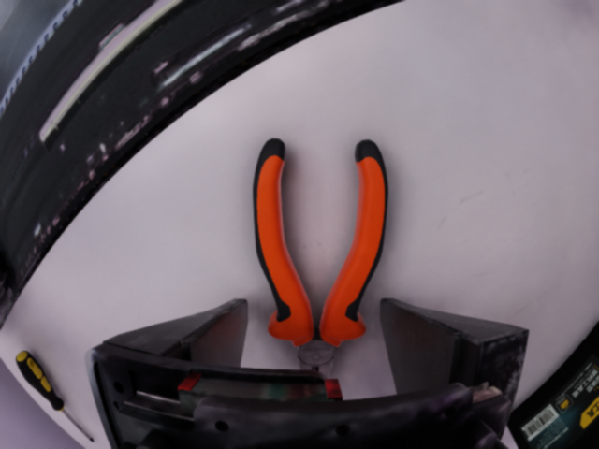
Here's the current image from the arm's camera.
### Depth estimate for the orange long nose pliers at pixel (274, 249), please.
Estimated at 4.3 inches.

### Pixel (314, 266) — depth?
Roughly 5.1 inches.

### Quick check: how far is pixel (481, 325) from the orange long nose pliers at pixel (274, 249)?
That's roughly 3.3 inches.

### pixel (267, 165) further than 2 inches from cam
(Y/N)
Y

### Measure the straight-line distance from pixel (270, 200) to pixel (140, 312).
Straight line: 4.7 inches.

